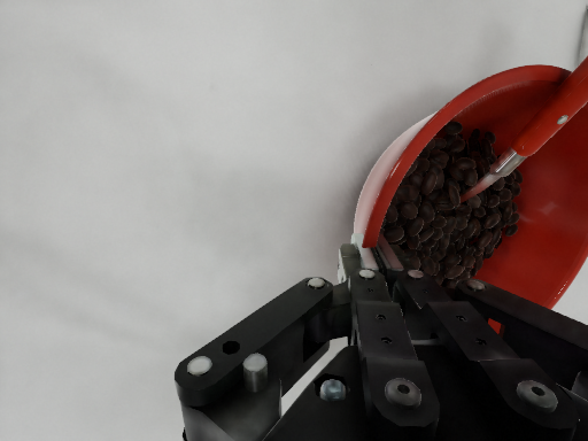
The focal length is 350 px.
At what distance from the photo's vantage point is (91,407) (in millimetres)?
190

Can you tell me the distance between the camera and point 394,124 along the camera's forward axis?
198 mm

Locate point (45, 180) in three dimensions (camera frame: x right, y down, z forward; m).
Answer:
(-0.103, -0.016, 0.146)

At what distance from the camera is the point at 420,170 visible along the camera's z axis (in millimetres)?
192

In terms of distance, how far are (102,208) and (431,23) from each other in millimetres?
187

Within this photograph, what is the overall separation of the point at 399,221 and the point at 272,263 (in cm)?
7.4

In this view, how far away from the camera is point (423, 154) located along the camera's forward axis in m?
0.192

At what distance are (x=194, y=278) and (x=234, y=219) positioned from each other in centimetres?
3.8

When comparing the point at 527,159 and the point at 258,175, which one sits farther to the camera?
the point at 527,159

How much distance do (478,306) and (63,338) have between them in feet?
0.598

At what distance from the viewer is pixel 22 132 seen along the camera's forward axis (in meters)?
0.138

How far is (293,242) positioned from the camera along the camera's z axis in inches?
7.90

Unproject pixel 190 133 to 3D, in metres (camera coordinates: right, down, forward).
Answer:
(-0.047, -0.039, 0.160)

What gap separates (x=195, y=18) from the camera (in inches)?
5.74

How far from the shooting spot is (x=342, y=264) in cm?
14.3

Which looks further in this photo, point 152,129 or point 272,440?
point 152,129

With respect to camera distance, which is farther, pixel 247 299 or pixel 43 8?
pixel 247 299
